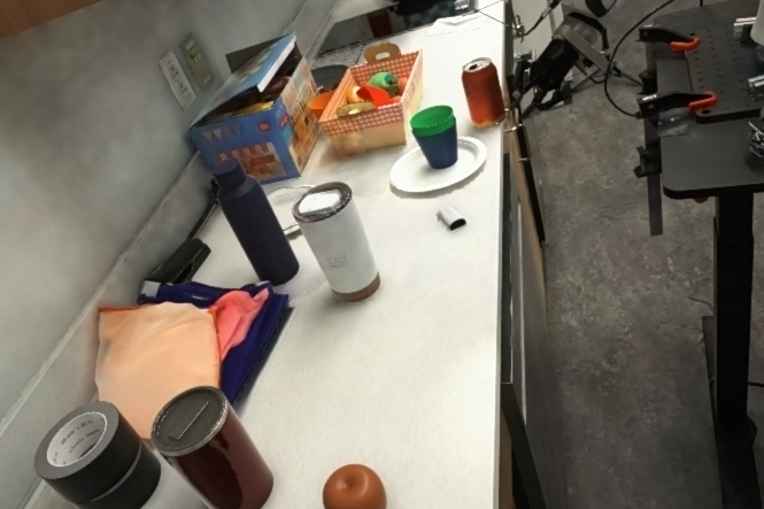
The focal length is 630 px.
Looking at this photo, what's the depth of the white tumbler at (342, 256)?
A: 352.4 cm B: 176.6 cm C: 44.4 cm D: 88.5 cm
D
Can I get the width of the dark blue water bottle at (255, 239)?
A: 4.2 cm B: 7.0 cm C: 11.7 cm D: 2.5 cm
B
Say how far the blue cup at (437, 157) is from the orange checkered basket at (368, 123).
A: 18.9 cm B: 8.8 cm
A
